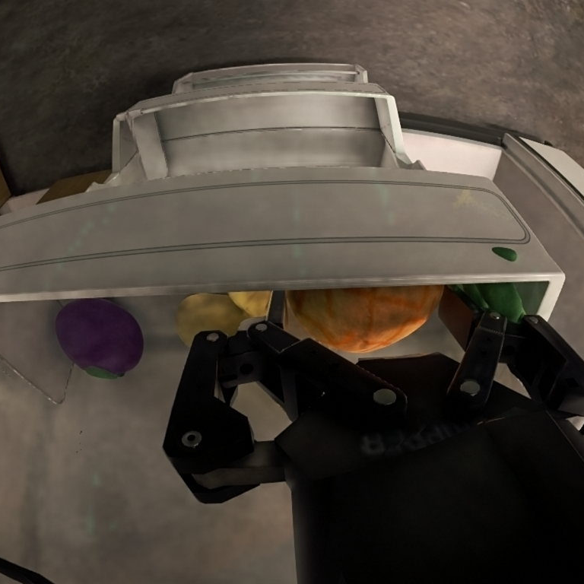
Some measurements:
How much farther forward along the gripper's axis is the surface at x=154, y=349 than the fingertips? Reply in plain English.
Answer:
Looking down the gripper's axis, the fingertips are behind the surface at x=154, y=349 by 7.6 centimetres.
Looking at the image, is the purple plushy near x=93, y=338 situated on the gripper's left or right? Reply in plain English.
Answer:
The side of the gripper that the purple plushy near x=93, y=338 is on is the left.
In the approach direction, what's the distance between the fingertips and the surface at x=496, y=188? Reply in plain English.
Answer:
The approach-axis offset between the TCP and the surface at x=496, y=188 is 1.0 centimetres.
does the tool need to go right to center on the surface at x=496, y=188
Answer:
Yes.
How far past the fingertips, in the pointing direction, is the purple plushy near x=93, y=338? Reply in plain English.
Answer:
Along where the gripper points, the separation between its tips and the purple plushy near x=93, y=338 is 0.6 centimetres.
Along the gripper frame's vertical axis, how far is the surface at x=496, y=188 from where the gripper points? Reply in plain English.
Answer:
The up/down move of the end effector in its own frame that lines it up with the surface at x=496, y=188 is 6.2 centimetres up.
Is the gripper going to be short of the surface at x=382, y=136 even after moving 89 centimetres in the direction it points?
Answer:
No.
